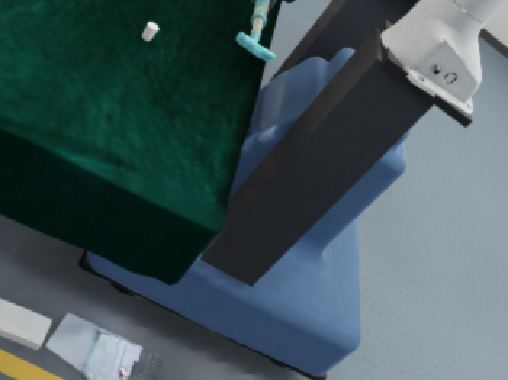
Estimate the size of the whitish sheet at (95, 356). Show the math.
Real size ~ 19.2 cm
Edges: (52, 336), (130, 373)
Apparent size = sqrt((130 - 52)**2 + (373 - 336)**2) = 86 px
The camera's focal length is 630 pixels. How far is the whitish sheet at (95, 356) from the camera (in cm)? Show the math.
Depth = focal length * real size / apparent size = 630 * 19.2 / 86 = 140.7 cm
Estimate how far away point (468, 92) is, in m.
1.155
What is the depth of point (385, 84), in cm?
113.2
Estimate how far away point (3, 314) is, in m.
1.332
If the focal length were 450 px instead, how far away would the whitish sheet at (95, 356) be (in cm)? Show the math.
Depth = focal length * real size / apparent size = 450 * 19.2 / 86 = 100.5 cm
